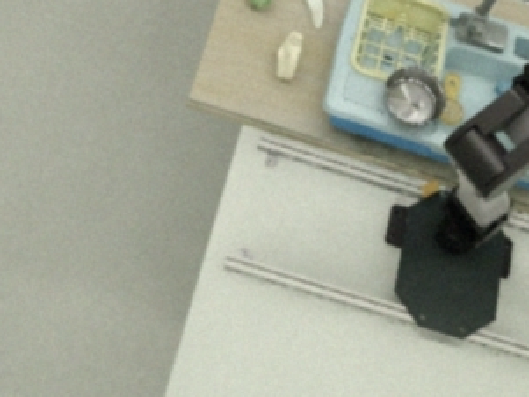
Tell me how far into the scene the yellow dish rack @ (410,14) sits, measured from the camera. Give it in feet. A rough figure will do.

7 ft.

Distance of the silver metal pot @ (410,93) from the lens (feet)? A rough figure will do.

6 ft.

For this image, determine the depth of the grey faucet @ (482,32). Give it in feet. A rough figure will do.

6 ft.

